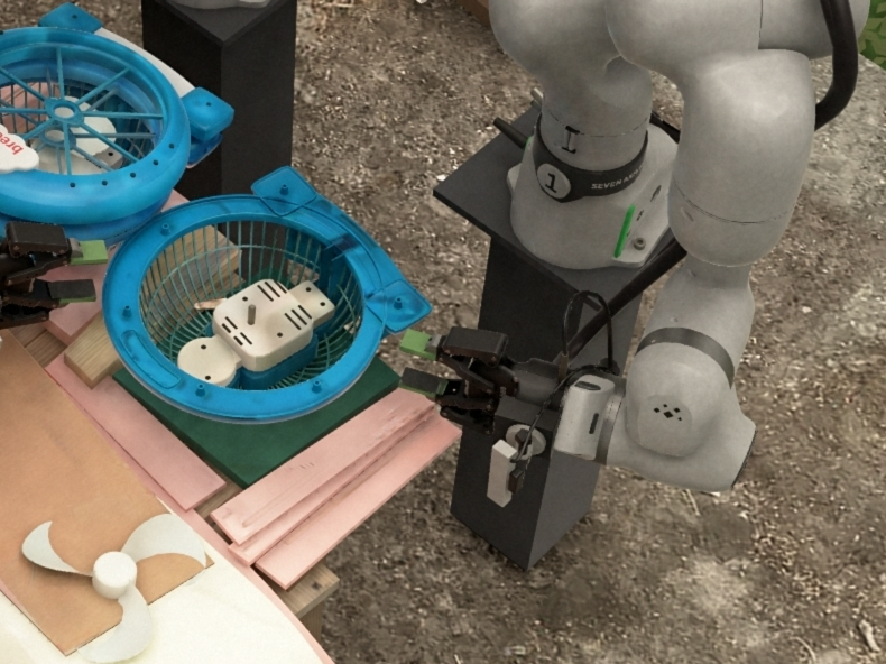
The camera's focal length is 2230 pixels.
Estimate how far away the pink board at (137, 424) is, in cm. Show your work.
Physical size ≈ 4.8 cm
Endpoints: (118, 444), (150, 412)
Size in the image = √((150 - 118)² + (444 - 412)²) = 45 px
Depth = focal length · physical size / size in the image = 2230 · 4.8 / 45 = 237.9 cm
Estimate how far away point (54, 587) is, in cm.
214.0
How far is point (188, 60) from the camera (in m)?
2.75
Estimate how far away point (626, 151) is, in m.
2.30
